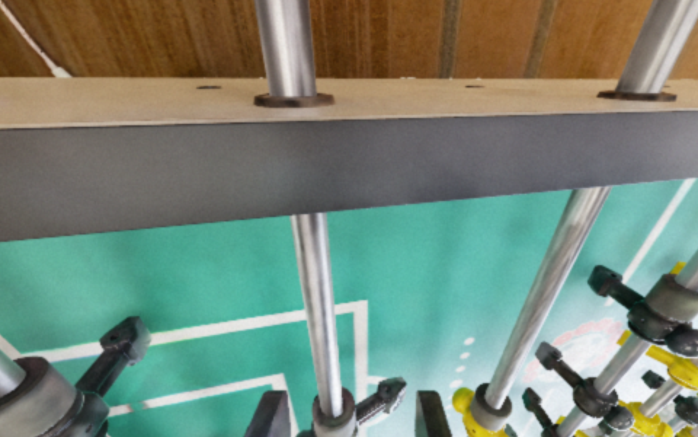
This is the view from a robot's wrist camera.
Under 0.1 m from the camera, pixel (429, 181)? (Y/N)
Y
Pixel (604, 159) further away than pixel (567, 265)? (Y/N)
N
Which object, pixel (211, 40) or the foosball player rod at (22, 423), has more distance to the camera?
pixel (211, 40)
